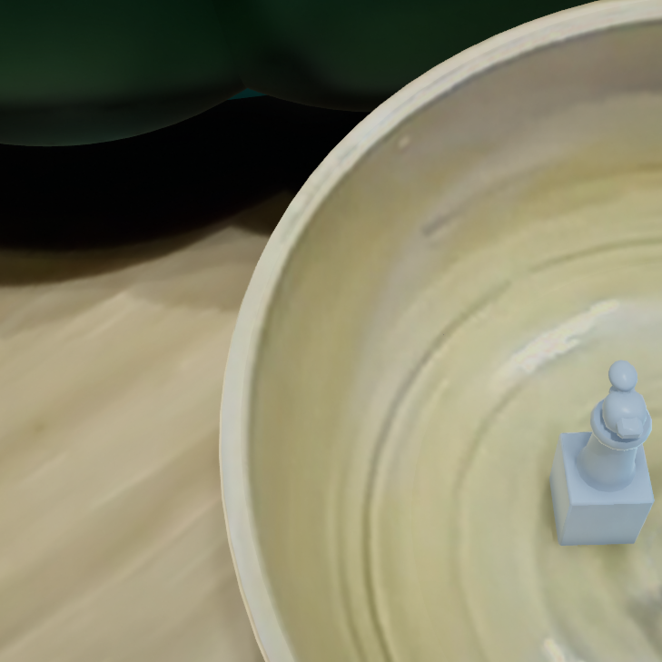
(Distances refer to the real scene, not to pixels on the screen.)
[INFO] distance from the point at 323,603 to the point at 374,168: 4.9 inches
[INFO] the point at 374,168 observed depth: 11.2 inches
[INFO] dist the point at 443,72 to the point at 467,566: 5.9 inches
[INFO] the point at 467,566 distance from lens: 11.7 inches
[INFO] direct distance the point at 621,489–the point at 346,209: 4.5 inches
[INFO] less depth (the point at 621,489 vs the point at 323,603): the point at 323,603
[INFO] estimated depth of the point at 443,72: 11.3 inches
[INFO] the point at 346,209 depth: 11.1 inches
